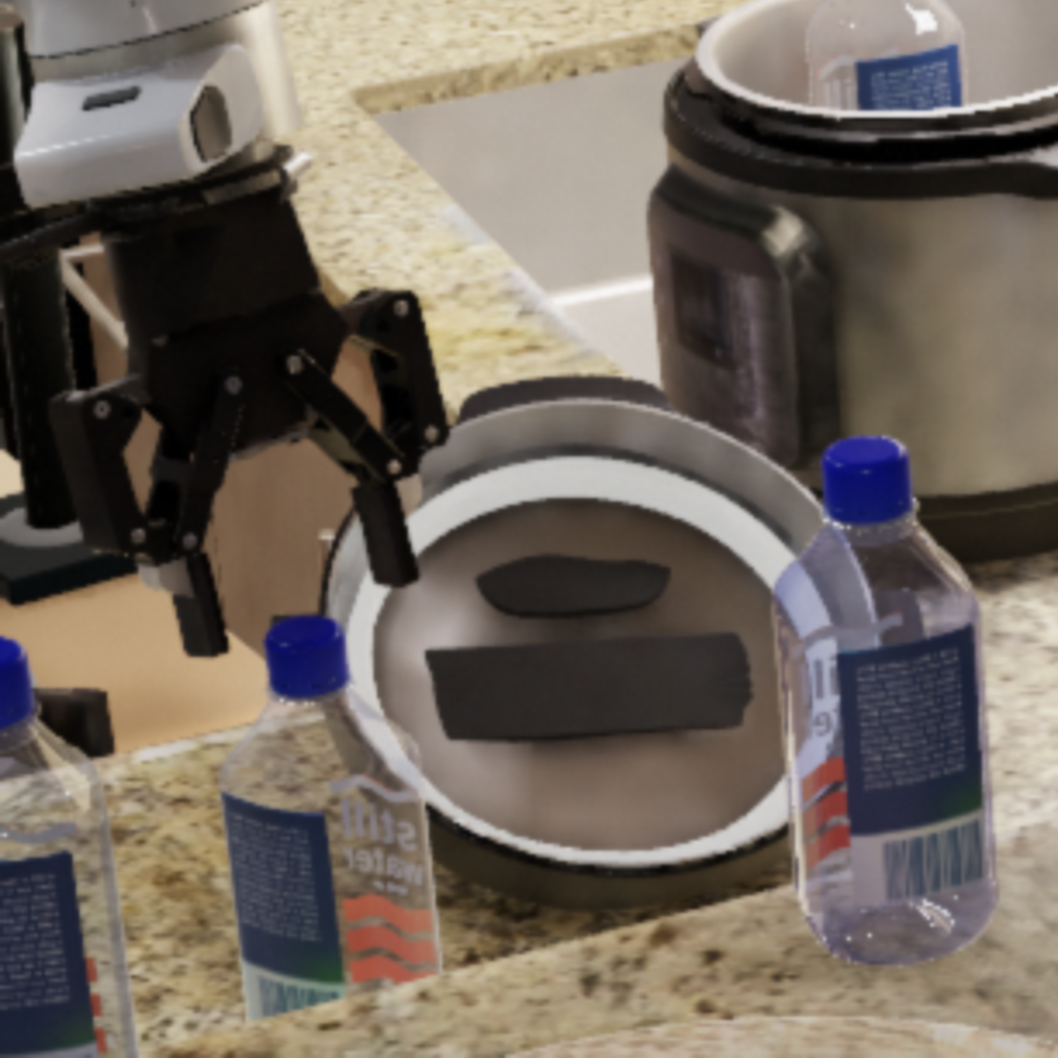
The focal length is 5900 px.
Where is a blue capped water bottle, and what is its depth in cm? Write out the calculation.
Position in the image: (866, 720)
Edges: (870, 526), (903, 964)
Span in pixels = √((903 − 870)² + (964 − 526)²) = 439 px
True span ≈ 15.4 cm
Distance from the camera = focal length × true span / span in pixels = 5900 × 15.4 / 439 = 207.0 cm
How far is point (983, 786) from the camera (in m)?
1.979
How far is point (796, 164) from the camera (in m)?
2.494
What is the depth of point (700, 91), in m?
2.558
